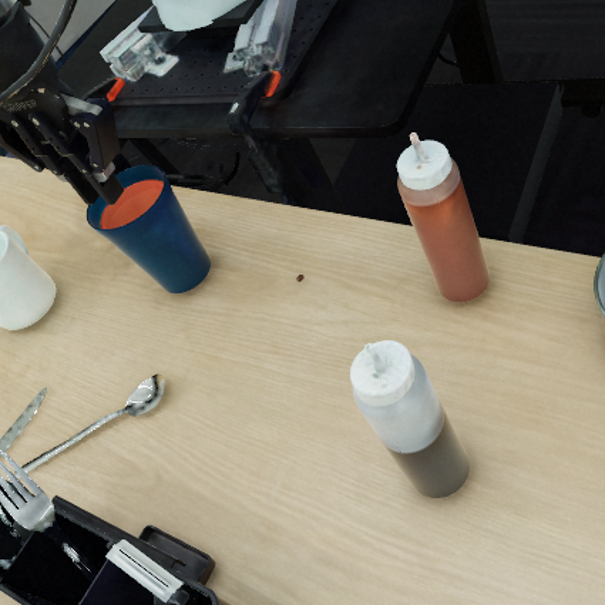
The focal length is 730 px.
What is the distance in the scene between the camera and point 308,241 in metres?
0.757

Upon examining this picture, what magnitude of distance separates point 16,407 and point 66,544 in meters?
0.282

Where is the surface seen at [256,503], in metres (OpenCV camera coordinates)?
(-0.036, 0.162, 0.596)

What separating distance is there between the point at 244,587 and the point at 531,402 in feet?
0.854

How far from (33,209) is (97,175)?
0.389 meters

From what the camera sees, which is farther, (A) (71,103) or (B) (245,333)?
(B) (245,333)

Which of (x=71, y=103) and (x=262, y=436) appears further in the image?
(x=262, y=436)

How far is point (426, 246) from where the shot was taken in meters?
0.586

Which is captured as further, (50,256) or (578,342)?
(50,256)

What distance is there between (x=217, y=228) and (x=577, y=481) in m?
0.481

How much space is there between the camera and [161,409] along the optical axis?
0.697m

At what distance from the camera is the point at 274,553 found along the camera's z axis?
1.852 feet

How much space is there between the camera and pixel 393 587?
512 millimetres

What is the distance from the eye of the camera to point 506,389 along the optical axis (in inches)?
22.37

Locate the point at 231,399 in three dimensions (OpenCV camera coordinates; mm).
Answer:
(-64, 88, 671)

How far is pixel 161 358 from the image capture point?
0.737 meters

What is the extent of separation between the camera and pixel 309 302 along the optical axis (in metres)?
0.705

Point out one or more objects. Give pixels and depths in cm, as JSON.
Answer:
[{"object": "blue cup", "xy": [181, 256], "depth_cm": 74.2}, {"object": "white mug", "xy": [9, 301], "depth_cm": 80.7}, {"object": "fork", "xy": [44, 520], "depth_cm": 52.2}, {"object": "white capped bottle", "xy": [440, 235], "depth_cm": 56.5}, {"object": "silver spoon", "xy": [135, 404], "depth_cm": 70.9}]
